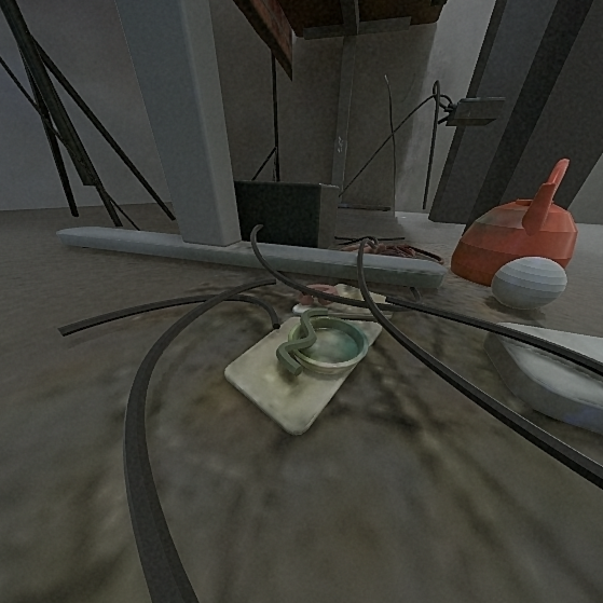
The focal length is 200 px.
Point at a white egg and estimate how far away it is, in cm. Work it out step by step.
Location: (517, 275)
Endpoints: (523, 257), (534, 308)
Size in the image = sqrt((534 - 523)^2 + (308 - 257)^2) = 52 px
Real size ≈ 5.6 cm
Distance from the camera = focal length * real size / size in the image = 200 * 5.6 / 52 = 21.5 cm
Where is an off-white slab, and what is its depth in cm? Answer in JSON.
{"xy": [285, 378], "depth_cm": 13.5}
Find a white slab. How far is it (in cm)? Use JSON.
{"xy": [602, 397], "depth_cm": 11.5}
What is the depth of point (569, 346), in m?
0.153
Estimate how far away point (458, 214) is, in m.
0.923
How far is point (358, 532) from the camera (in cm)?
8.0
